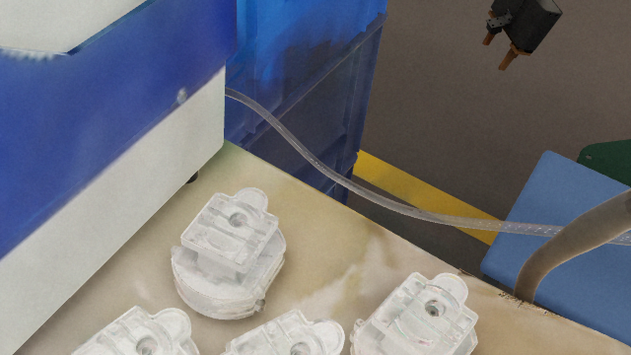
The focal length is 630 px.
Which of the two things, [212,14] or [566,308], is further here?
[566,308]

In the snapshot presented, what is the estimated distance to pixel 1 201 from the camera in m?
0.28

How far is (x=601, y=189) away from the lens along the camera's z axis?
2.966 feet

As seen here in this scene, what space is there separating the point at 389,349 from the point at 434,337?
3.0cm

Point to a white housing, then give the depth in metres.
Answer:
(245, 260), 0.367 metres

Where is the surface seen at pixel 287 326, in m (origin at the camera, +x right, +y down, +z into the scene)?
(-0.015, 0.081, 0.341)

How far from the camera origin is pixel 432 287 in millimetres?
361

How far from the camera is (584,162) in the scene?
1.25m

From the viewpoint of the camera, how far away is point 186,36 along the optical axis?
1.135ft

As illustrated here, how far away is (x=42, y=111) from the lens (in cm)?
27.9

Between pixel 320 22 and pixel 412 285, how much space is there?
1.522 feet

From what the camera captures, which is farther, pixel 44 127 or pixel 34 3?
pixel 44 127

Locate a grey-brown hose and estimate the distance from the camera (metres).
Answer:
[605,223], 0.257 metres

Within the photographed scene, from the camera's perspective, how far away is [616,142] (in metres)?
1.30

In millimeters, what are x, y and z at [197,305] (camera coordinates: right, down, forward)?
(-72, 78, 382)

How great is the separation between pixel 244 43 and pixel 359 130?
488mm

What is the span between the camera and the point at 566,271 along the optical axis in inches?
31.52

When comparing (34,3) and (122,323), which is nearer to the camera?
(34,3)

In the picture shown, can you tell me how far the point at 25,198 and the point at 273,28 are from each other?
413mm
